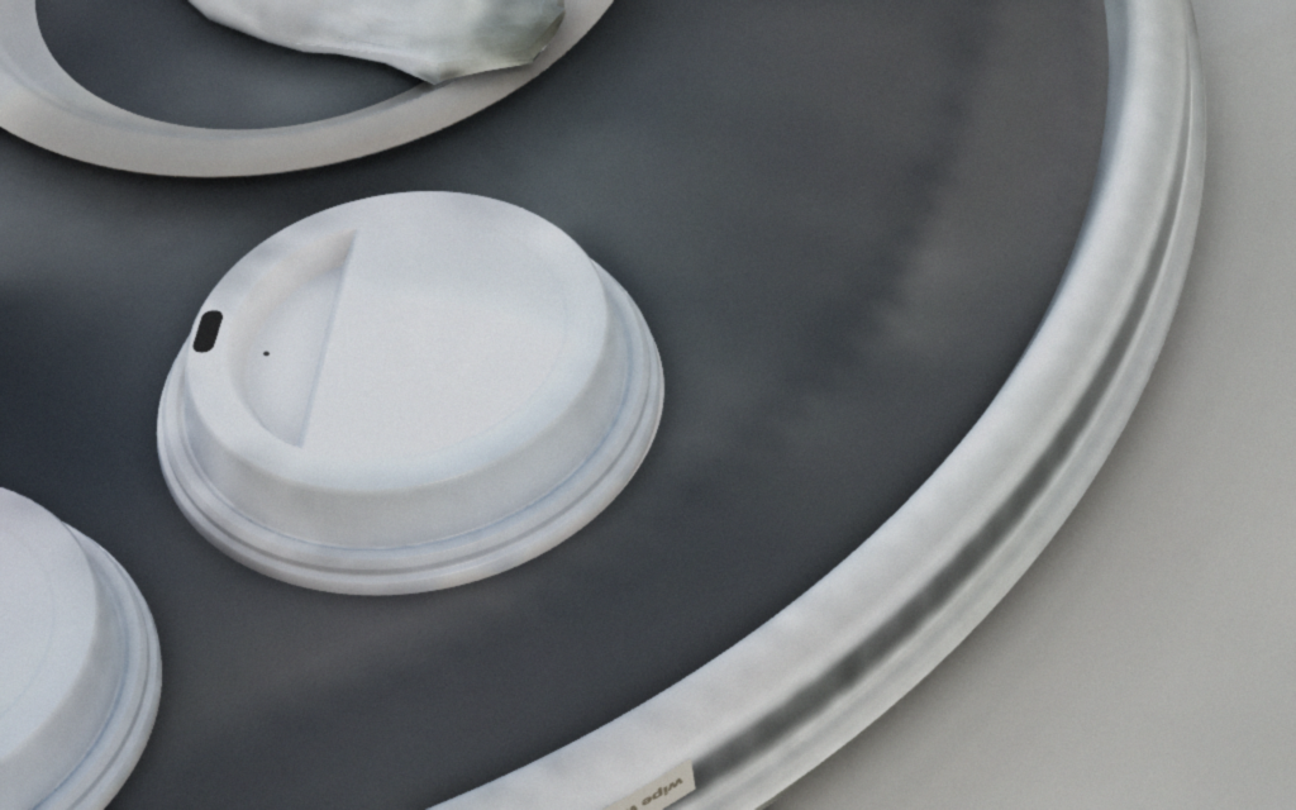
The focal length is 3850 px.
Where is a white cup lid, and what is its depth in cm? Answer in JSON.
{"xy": [444, 411], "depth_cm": 67.4}
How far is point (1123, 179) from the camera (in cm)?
70.9
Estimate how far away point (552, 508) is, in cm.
67.0
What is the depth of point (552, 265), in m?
0.70
